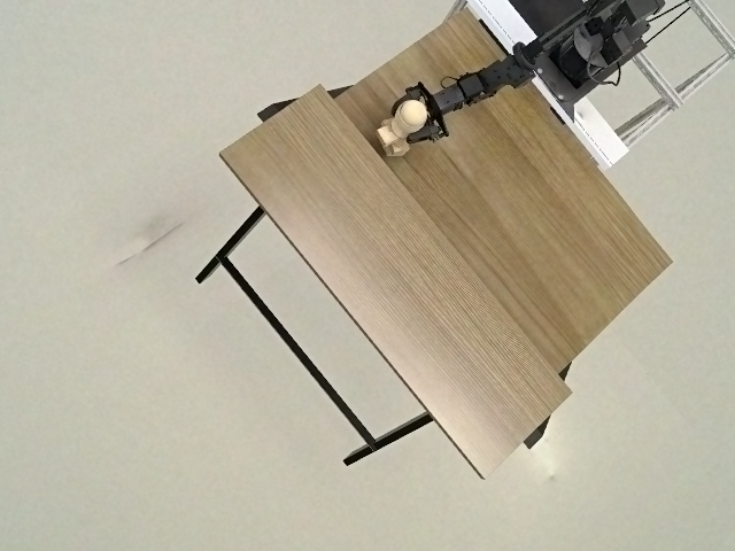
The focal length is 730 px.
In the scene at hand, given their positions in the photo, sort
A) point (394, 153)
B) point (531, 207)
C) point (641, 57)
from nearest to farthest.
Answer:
point (394, 153)
point (531, 207)
point (641, 57)

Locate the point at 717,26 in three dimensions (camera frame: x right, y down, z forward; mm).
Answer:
(746, -530, 1553)

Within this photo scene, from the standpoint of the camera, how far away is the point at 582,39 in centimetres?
134.2

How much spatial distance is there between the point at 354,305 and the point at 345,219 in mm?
134

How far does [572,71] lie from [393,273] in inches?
23.45

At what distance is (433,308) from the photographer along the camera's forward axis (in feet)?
3.68

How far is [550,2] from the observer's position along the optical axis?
175.0 cm

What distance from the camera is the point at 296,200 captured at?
110.5 centimetres

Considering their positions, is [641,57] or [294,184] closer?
[294,184]

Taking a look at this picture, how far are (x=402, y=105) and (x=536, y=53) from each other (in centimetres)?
22.8

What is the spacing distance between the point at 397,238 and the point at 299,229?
15.5cm

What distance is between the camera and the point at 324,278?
3.580 ft

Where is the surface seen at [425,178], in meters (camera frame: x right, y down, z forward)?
(0.104, -0.174, 1.309)

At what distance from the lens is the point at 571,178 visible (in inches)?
54.33

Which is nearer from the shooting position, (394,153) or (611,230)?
(394,153)

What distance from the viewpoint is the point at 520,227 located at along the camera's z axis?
1.33 m

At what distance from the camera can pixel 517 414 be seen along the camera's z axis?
112.0 cm
